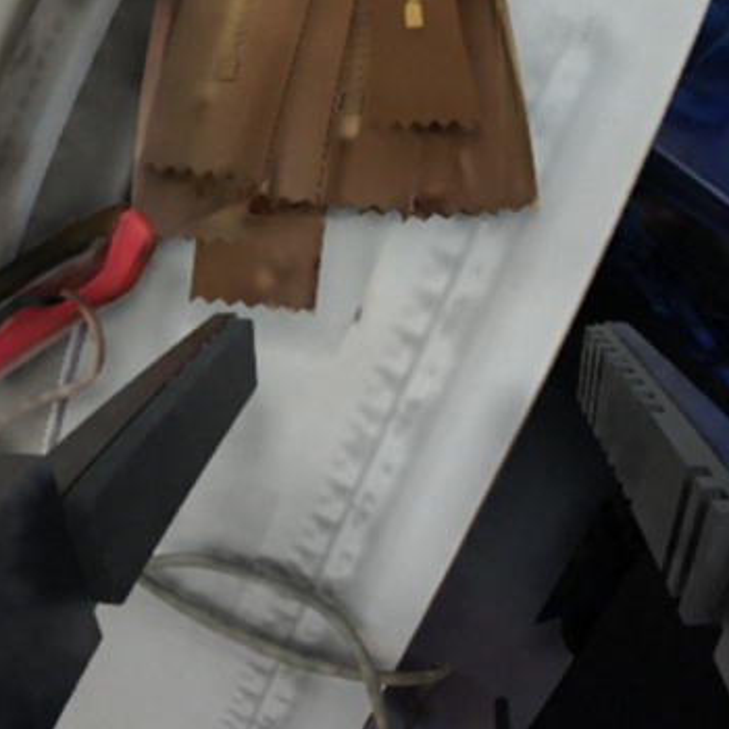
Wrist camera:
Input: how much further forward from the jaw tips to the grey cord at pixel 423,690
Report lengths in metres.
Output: About 0.048 metres.
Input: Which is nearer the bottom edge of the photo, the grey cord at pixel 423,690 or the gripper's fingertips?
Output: The grey cord at pixel 423,690.
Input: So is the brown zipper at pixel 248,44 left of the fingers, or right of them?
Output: Left.
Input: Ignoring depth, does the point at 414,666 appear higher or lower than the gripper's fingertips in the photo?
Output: Lower.
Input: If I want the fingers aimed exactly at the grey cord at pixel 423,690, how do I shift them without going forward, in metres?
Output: Right by 0.001 metres, down by 0.129 metres.
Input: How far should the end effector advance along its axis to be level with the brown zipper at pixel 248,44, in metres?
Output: About 0.054 metres.
